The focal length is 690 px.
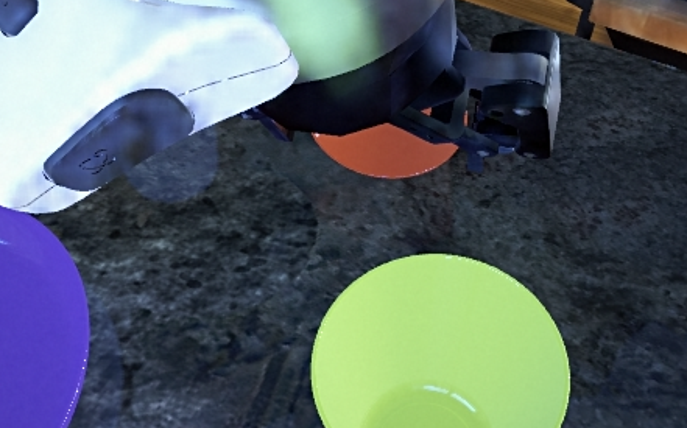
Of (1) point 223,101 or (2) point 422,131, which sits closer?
(1) point 223,101

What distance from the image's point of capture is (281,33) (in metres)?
0.130

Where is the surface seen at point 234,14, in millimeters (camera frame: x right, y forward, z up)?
(-19, 120, 35)

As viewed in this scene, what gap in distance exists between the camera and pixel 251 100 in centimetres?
14.9

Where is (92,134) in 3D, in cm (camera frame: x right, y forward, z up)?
(-4.7, 13.5, 1.5)

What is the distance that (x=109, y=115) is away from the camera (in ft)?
0.434

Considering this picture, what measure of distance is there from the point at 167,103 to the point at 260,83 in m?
0.019

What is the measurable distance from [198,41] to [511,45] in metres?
0.129

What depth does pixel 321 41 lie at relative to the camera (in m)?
0.135

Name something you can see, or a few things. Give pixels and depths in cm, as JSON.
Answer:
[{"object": "green cup", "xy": [491, 361], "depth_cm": 25.1}]

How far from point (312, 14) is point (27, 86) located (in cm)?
5.6

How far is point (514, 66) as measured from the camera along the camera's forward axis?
217 millimetres

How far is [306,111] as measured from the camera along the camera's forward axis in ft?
0.622

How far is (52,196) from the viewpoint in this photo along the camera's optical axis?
0.149m

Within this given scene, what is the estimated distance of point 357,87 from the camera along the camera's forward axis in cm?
17.8

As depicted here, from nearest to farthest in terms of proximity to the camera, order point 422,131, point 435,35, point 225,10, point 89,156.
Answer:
1. point 225,10
2. point 89,156
3. point 435,35
4. point 422,131

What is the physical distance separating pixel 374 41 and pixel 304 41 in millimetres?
17

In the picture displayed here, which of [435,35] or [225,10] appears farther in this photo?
[435,35]
